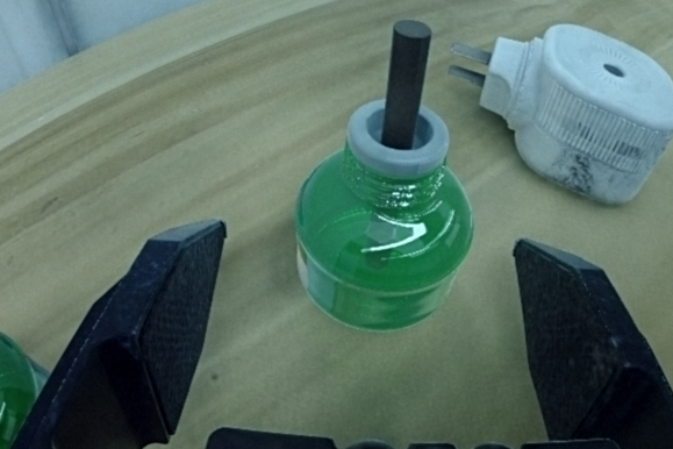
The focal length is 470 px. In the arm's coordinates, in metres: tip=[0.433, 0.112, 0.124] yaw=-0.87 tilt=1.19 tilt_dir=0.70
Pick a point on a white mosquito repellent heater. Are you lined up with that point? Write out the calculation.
White mosquito repellent heater: pixel (563, 98)
Where the gripper would land if it went straight down: (372, 290)
Error right in the image: about 0.060 m
Error up in the image: about 0.054 m
Image right, in the arm's axes = (cos(yaw), sin(yaw)) = (cos(-0.87), sin(-0.87)) = (0.645, -0.764)
Image up, in the arm's axes = (-sin(yaw), cos(yaw)) = (0.764, 0.645)
Move = error right * image right + error up * image up = 0.060 * (0.645, -0.764) + 0.054 * (0.764, 0.645) = (0.080, -0.011) m
Goal = tip + move = (0.433, 0.112) + (0.080, -0.011) = (0.513, 0.101) m
Length of the move = sqrt(0.080^2 + (-0.011)^2) = 0.081 m
Lined up (within 0.02 m)? 0.081 >= 0.02, so no
